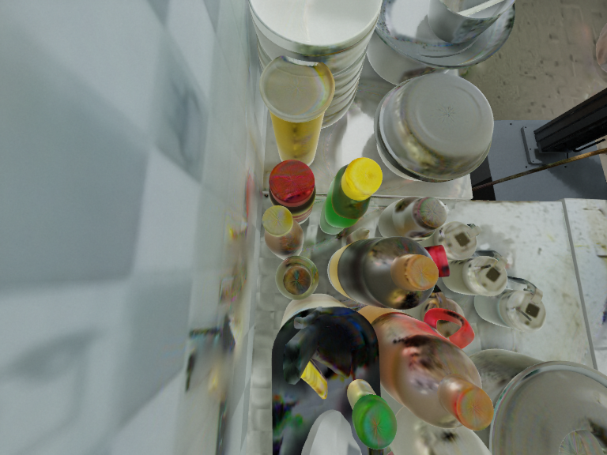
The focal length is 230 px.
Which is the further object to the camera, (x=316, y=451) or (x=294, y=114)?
(x=294, y=114)

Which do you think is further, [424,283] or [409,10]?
[409,10]

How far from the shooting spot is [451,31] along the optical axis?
46.3cm

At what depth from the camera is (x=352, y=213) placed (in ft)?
1.133

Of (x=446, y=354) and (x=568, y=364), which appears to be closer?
(x=446, y=354)

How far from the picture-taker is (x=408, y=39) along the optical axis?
1.651 feet

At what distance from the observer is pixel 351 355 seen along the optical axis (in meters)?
0.309

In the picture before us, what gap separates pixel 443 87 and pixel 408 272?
0.430m

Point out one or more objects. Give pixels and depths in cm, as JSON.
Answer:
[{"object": "sauce bottle", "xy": [405, 375], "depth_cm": 26.5}, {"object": "upturned bowl", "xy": [444, 123], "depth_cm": 44.9}]

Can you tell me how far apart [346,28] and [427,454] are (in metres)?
0.649

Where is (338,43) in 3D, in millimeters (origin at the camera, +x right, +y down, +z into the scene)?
(51, -266, 339)

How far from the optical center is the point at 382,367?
31.0 centimetres

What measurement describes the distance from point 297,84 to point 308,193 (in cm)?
16.8

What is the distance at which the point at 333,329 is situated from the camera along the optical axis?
277 millimetres

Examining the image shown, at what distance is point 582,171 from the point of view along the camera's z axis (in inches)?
42.84

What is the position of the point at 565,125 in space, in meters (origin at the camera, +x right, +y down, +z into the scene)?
(1.087, -0.425, 0.972)

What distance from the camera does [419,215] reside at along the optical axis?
15.91 inches

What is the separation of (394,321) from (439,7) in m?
0.579
